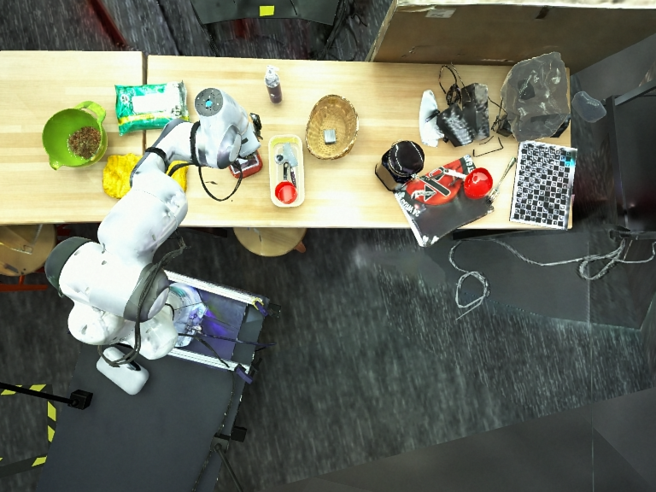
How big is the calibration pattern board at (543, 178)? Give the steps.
Actual size ≈ 30.1 cm
Edge pixels: (538, 225), (548, 143)
Size in pixels = sqrt((548 - 538)^2 + (225 - 143)^2) = 83 px
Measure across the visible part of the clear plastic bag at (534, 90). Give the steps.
Actual size ≈ 26.3 cm
Edge pixels: (529, 58), (542, 138)
Size in pixels = sqrt((542 - 529)^2 + (138 - 58)^2) = 81 px
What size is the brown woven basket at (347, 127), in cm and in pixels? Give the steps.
Actual size ≈ 22.1 cm
Edge pixels: (322, 158), (342, 96)
Size in pixels = sqrt((342 - 322)^2 + (158 - 96)^2) = 65 px
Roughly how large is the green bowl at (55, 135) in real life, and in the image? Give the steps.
Actual size ≈ 19.6 cm
Edge pixels: (42, 139), (105, 131)
Size in pixels = sqrt((105 - 42)^2 + (139 - 131)^2) = 64 px
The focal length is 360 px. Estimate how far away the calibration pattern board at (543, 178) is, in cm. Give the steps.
Distance from the camera = focal length * actual size / size in pixels = 360 * 30.1 / 83 = 130.6 cm
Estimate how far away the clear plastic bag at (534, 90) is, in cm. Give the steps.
Distance from the camera = focal length * actual size / size in pixels = 360 * 26.3 / 81 = 116.9 cm
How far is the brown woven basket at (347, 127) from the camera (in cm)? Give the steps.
Distance from the camera = focal length * actual size / size in pixels = 360 * 22.1 / 65 = 122.4 cm
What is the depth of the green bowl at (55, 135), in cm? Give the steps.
Distance from the camera = focal length * actual size / size in pixels = 360 * 19.6 / 64 = 110.3 cm
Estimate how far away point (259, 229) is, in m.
1.587
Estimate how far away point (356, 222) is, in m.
1.288
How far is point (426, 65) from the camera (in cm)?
131.9
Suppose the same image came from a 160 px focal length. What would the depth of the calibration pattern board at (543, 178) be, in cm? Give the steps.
Distance from the camera = focal length * actual size / size in pixels = 160 * 30.1 / 83 = 58.0 cm
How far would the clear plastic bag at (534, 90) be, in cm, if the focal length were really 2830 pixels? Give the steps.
Distance from the camera = focal length * actual size / size in pixels = 2830 * 26.3 / 81 = 918.9 cm
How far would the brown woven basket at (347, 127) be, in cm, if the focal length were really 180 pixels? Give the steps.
Distance from the camera = focal length * actual size / size in pixels = 180 * 22.1 / 65 = 61.2 cm
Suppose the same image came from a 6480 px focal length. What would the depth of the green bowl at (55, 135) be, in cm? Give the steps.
Distance from the camera = focal length * actual size / size in pixels = 6480 * 19.6 / 64 = 1984.5 cm
